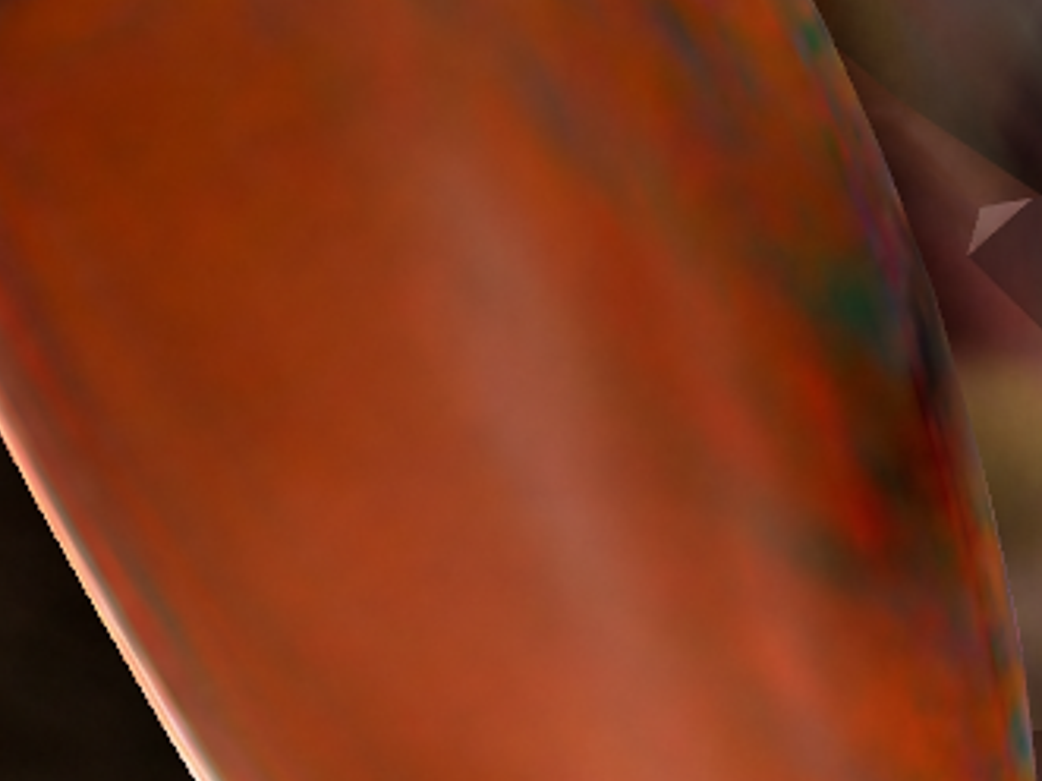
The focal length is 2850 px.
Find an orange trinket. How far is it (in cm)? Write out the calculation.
Location: (253, 285)
Opposite edges: (9, 450), (849, 77)
Span in the image = √((849 − 9)² + (450 − 77)²) = 919 px
Physical span ≈ 2.9 cm
Depth = focal length × physical span / span in the image = 2850 × 2.9 / 919 = 9.0 cm
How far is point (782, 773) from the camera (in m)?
0.086
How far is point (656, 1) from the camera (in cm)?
8.4
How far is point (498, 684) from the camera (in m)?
0.084
